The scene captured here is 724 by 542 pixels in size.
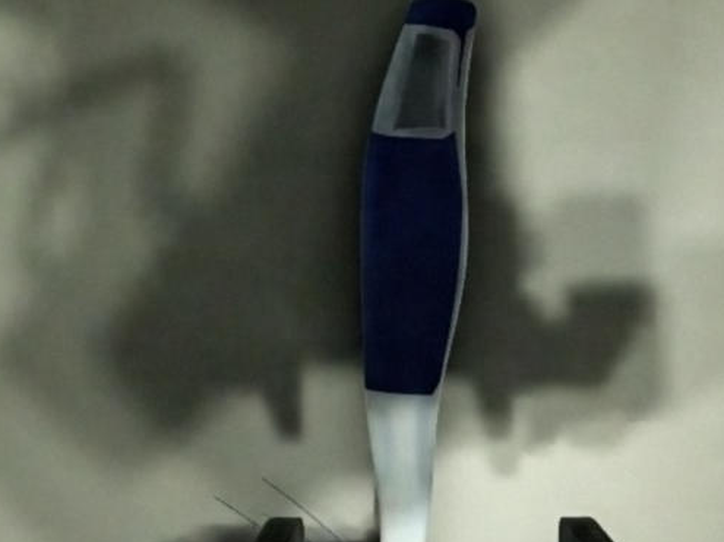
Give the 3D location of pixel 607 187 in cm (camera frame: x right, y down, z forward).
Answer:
(6.5, -2.2, 22.2)

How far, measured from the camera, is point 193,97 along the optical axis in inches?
9.01

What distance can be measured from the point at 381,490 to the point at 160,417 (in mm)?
65

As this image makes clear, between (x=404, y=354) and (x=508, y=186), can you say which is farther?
(x=508, y=186)

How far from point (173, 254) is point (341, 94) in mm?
62

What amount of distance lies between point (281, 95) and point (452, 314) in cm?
7.6

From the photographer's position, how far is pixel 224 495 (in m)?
0.226

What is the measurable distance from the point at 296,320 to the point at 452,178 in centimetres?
5.7

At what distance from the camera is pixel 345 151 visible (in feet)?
0.742

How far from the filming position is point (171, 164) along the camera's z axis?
0.229 meters

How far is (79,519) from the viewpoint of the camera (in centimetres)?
22.8

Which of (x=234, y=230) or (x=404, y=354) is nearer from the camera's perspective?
(x=404, y=354)

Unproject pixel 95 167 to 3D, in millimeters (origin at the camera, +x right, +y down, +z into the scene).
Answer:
(-71, -28, 230)

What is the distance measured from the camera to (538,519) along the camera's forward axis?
0.725ft

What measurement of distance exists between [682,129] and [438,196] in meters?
0.072

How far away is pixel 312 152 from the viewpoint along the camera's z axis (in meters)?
0.227

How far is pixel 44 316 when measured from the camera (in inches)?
9.04

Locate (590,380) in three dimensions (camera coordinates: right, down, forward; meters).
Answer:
(0.060, 0.029, 0.221)

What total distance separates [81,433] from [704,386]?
16.4cm

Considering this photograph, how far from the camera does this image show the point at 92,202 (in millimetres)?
230
